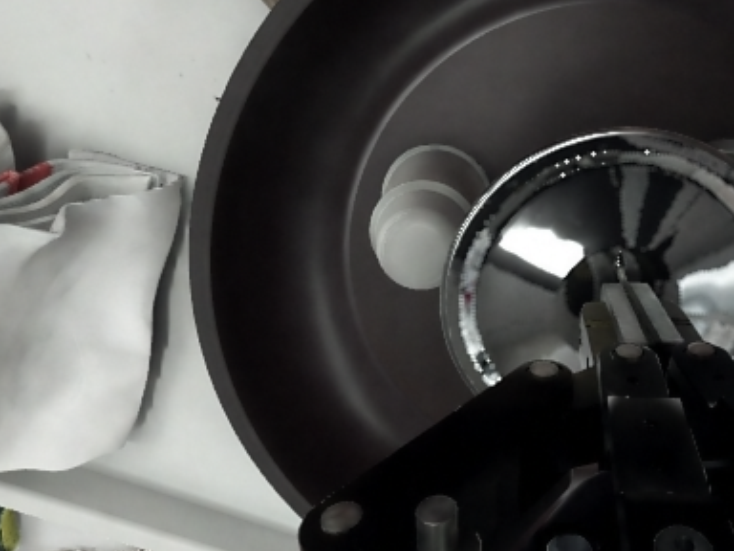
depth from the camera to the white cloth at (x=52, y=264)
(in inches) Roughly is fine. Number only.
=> 11
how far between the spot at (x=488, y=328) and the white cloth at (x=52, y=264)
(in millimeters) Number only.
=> 179
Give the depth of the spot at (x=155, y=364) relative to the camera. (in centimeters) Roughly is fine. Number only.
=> 33
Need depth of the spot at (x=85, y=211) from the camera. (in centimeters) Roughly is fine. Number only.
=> 26
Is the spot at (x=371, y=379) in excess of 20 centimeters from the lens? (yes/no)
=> yes
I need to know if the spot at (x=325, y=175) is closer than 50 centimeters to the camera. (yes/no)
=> yes
